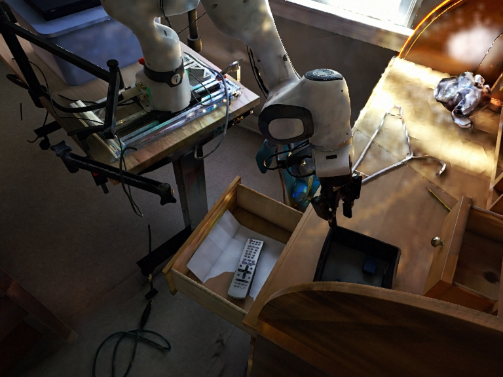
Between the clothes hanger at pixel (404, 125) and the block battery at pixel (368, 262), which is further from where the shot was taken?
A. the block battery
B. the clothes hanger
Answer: B
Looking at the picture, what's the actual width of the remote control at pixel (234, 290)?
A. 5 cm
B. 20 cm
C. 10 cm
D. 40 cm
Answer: A
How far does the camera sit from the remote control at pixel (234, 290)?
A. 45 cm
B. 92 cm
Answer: B
